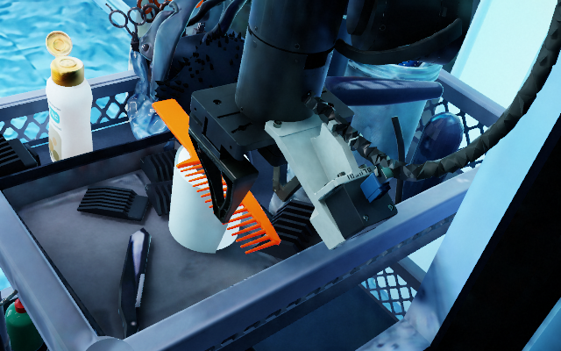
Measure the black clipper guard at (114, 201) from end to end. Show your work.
Real size ≈ 6.2 cm
Edges: (84, 196), (147, 207)
Size in the image = sqrt((147 - 84)^2 + (207 - 196)^2) = 64 px
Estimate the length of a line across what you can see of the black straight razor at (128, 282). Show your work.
Real size ≈ 1.9 cm
Edges: (120, 281), (142, 284)
Size in the image = sqrt((142 - 120)^2 + (284 - 281)^2) = 22 px
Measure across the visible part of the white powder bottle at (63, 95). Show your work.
Real size ≈ 4.2 cm
Edges: (47, 96), (92, 94)
Size in the image = sqrt((92 - 47)^2 + (96 - 94)^2) = 45 px
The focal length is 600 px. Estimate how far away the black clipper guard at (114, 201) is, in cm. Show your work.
Depth = focal length * real size / size in the image = 600 * 6.2 / 64 = 58.1 cm
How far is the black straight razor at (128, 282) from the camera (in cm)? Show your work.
Depth = focal length * real size / size in the image = 600 * 1.9 / 22 = 51.8 cm
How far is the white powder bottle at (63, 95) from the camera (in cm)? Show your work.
Depth = focal length * real size / size in the image = 600 * 4.2 / 45 = 56.0 cm
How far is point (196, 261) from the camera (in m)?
0.553
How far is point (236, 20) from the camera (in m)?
1.476
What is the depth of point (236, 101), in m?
0.406
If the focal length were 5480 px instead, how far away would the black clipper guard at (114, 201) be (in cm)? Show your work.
Depth = focal length * real size / size in the image = 5480 * 6.2 / 64 = 530.9 cm
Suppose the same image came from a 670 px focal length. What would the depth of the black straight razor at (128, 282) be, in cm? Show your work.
Depth = focal length * real size / size in the image = 670 * 1.9 / 22 = 57.9 cm
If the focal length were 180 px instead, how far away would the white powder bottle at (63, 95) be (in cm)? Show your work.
Depth = focal length * real size / size in the image = 180 * 4.2 / 45 = 16.8 cm
